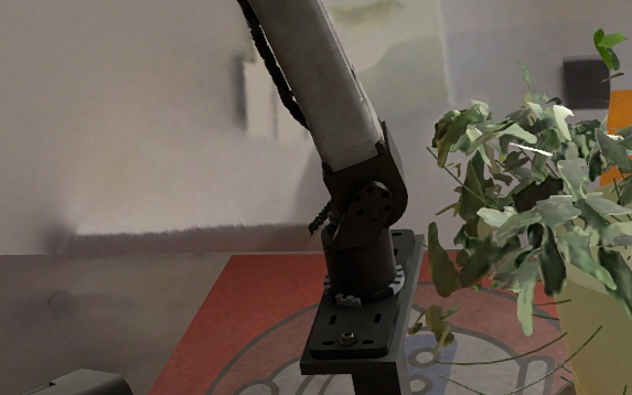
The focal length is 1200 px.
The spot at pixel (486, 160) — depth (centimetres)? Reply in plain English.
Answer: The camera is 83.1 cm from the spot at pixel (486, 160).
The spot at pixel (330, 67) — depth (centimetres)? Reply in plain English.
Answer: The camera is 98.4 cm from the spot at pixel (330, 67).
The spot at pixel (533, 220) — depth (centimetres)? Reply in plain English.
Answer: The camera is 72.3 cm from the spot at pixel (533, 220).
The spot at pixel (485, 268) — depth (centimetres)? Reply in plain English.
Answer: The camera is 76.4 cm from the spot at pixel (485, 268).
The spot at pixel (402, 275) — depth (centimetres)? Reply in plain English.
Answer: The camera is 109.4 cm from the spot at pixel (402, 275).
The spot at pixel (367, 323) — depth (centimetres)? Reply in plain English.
Answer: The camera is 104.9 cm from the spot at pixel (367, 323).
What's the distance from my viewpoint to the spot at pixel (394, 349) (centimetres)? Reply in plain English.
Answer: Somewhere near 102.6 cm.
So how far is the spot at pixel (486, 160) from the spot at pixel (402, 275) (centimetres)? Reply in plain English.
Answer: My estimate is 28.3 cm.
